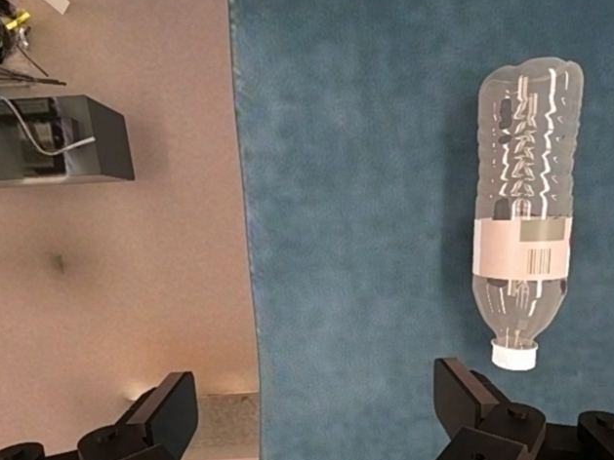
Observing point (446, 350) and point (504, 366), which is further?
point (446, 350)

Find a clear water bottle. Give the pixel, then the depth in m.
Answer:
(529, 204), 0.264 m

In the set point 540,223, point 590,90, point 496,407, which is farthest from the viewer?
point 590,90

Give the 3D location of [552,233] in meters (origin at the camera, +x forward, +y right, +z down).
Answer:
(0.262, 0.164, 0.004)

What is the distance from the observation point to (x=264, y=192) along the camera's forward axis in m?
0.327

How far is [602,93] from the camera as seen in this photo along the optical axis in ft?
1.053

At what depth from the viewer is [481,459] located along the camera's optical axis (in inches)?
2.72

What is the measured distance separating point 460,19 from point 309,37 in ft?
0.370

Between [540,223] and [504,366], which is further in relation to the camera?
[504,366]

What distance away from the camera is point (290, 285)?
0.329 metres

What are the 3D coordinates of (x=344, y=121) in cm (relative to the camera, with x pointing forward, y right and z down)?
(32.4, 3.0, -8.1)

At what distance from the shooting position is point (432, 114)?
0.323 meters

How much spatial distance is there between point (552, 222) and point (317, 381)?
0.709 feet

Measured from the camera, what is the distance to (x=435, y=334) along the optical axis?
1.081 ft

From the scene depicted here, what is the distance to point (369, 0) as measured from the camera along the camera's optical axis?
12.65 inches

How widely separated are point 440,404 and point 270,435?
0.825ft

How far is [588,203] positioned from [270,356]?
29.1 cm

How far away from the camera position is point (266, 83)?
324mm
